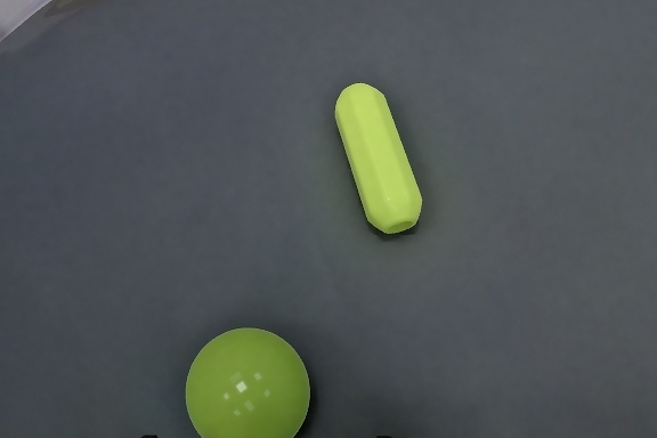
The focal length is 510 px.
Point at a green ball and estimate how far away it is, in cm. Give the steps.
Pixel: (242, 379)
Edge pixels: (186, 393), (309, 393)
Apparent size = 309 - 186 = 123 px
True size ≈ 3.4 cm
Distance from the camera = focal length × true size / apparent size = 510 × 3.4 / 123 = 14.1 cm
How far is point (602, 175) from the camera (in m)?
0.18
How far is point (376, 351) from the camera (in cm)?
16.4
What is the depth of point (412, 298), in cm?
16.9
